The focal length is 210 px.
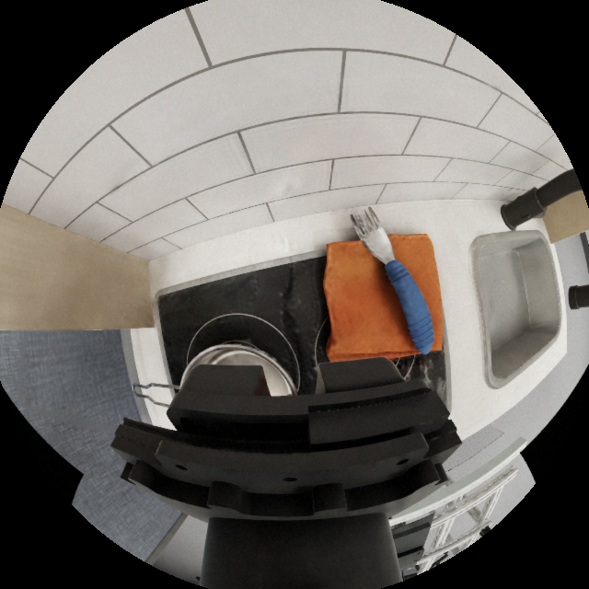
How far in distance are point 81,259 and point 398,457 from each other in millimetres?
204

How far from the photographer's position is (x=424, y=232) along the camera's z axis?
0.17 metres

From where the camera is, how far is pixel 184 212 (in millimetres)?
133

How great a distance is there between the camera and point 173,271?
0.19 meters

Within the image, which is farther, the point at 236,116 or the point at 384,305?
the point at 384,305

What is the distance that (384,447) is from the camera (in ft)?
0.09

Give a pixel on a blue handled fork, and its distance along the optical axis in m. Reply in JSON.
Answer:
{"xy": [420, 319], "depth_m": 0.141}

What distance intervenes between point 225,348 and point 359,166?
157mm

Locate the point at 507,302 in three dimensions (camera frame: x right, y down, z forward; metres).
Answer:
(0.343, 0.013, 0.216)

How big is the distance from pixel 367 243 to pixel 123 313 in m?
0.22

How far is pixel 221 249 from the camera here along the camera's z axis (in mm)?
188

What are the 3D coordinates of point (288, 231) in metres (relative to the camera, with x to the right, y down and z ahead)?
(-0.005, -0.057, 0.185)

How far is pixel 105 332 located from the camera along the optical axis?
0.21 m

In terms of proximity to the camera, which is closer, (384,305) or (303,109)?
(303,109)

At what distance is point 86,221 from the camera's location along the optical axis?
9.1 cm

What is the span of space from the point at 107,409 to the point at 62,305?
194 millimetres

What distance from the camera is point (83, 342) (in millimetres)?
167

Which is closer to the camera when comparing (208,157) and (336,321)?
(208,157)
